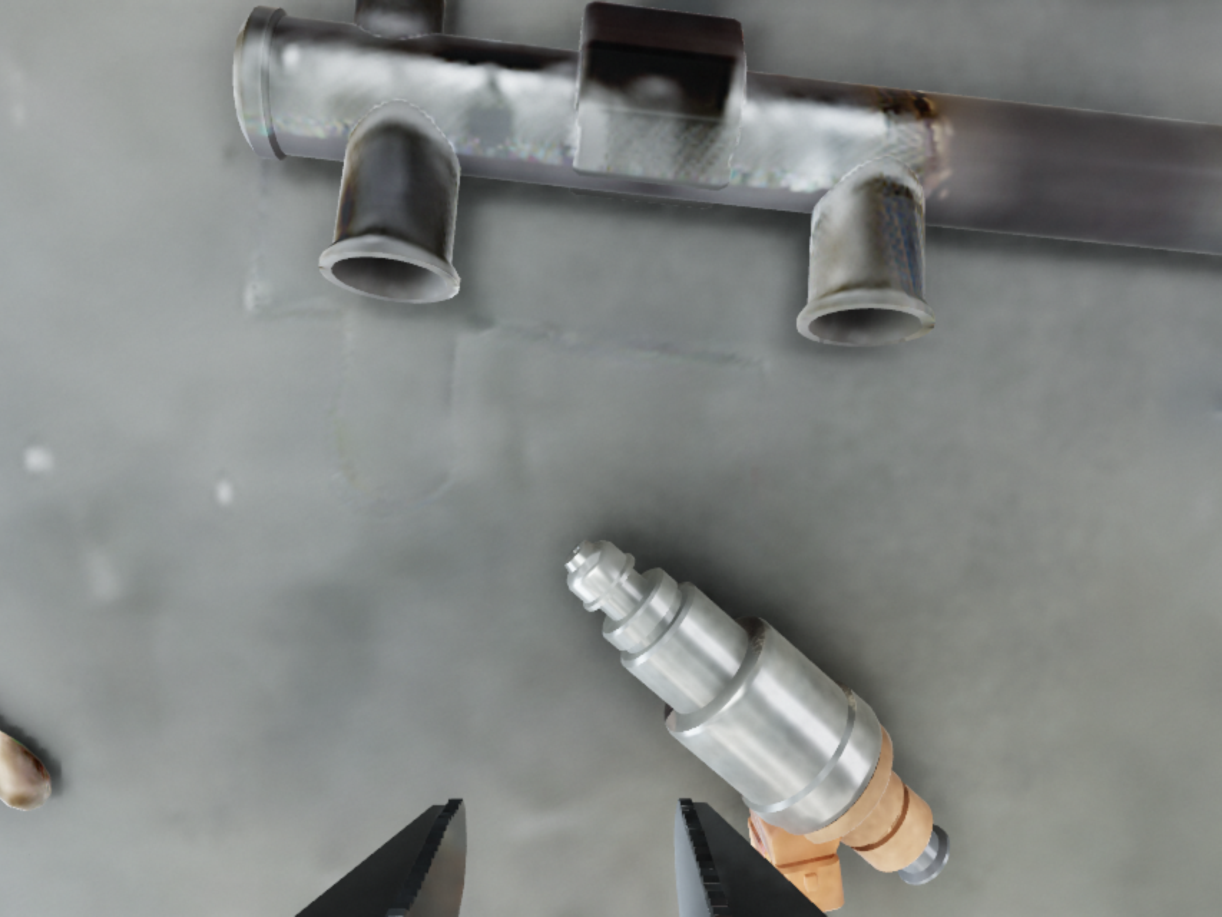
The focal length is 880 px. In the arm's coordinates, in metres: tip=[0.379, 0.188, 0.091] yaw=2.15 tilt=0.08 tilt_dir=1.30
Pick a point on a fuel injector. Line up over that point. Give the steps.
Fuel injector: at (808, 728)
Spot straight below the gripper: (560, 565)
Gap right in the image: about 0.036 m
Gap up in the image: about -0.019 m
Image right, in the arm's axes = (cos(yaw), sin(yaw)) = (cos(2.15), sin(2.15)) = (-0.547, 0.837)
Image up, in the arm's axes = (-sin(yaw), cos(yaw)) = (-0.837, -0.547)
Move = gap right * image right + gap up * image up = 0.036 * (-0.547, 0.837) + (-0.019) * (-0.837, -0.547) = (-0.004, 0.041) m
Goal = tip + move = (0.379, 0.188) + (-0.004, 0.041) = (0.375, 0.229) m
Distance to move = sqrt((-0.004)^2 + 0.041^2) = 0.041 m
Lined up before moving (within 0.02 m)? 0.041 >= 0.02, so no
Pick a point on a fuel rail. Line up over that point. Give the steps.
Fuel rail: at (863, 156)
Spot straight below the gripper: (560, 565)
Gap right in the image: about 0.041 m
Gap up in the image: about 0.062 m
Image right, in the arm's axes = (cos(yaw), sin(yaw)) = (cos(2.15), sin(2.15)) = (-0.547, 0.837)
Image up, in the arm's axes = (-sin(yaw), cos(yaw)) = (-0.837, -0.547)
Move = gap right * image right + gap up * image up = 0.041 * (-0.547, 0.837) + 0.062 * (-0.837, -0.547) = (-0.074, 0.000) m
Goal = tip + move = (0.379, 0.188) + (-0.074, 0.000) = (0.305, 0.188) m
Distance to move = sqrt((-0.074)^2 + 0.000^2) = 0.074 m
Lined up before moving (within 0.02 m)? 0.074 >= 0.02, so no
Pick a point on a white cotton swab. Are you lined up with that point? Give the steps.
White cotton swab: at (26, 771)
Spot straight below the gripper: (560, 565)
Gap right in the image: about -0.086 m
Gap up in the image: about -0.032 m
Image right, in the arm's axes = (cos(yaw), sin(yaw)) = (cos(2.15), sin(2.15)) = (-0.547, 0.837)
Image up, in the arm's axes = (-sin(yaw), cos(yaw)) = (-0.837, -0.547)
Move = gap right * image right + gap up * image up = -0.086 * (-0.547, 0.837) + (-0.032) * (-0.837, -0.547) = (0.074, -0.054) m
Goal = tip + move = (0.379, 0.188) + (0.074, -0.054) = (0.453, 0.134) m
Distance to move = sqrt(0.074^2 + (-0.054)^2) = 0.092 m
Lined up (within 0.02 m)? 0.092 >= 0.02, so no
